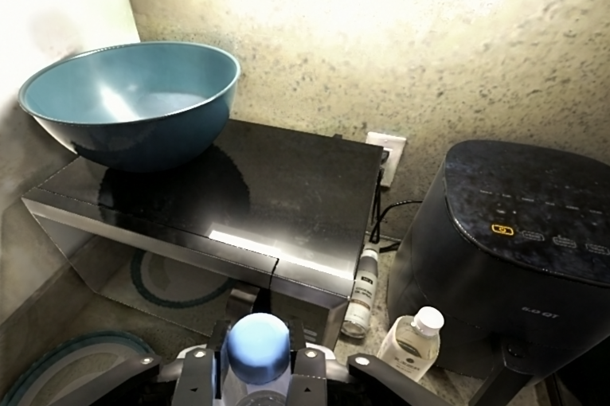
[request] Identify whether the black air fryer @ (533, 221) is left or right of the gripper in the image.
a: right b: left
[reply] a: right
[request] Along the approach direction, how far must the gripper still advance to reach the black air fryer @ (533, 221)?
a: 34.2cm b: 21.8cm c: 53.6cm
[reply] b: 21.8cm
